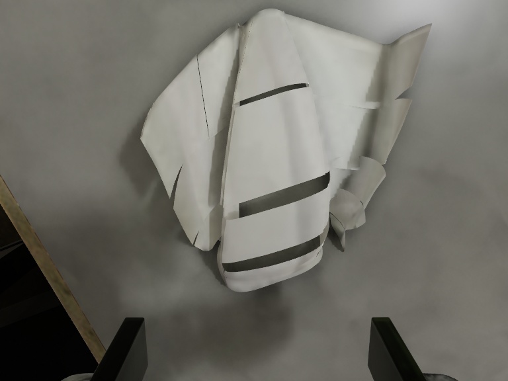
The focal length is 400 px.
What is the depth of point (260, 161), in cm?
17.7
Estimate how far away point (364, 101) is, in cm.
21.0
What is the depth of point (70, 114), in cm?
22.1
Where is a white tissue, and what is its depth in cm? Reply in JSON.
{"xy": [360, 139], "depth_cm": 21.4}
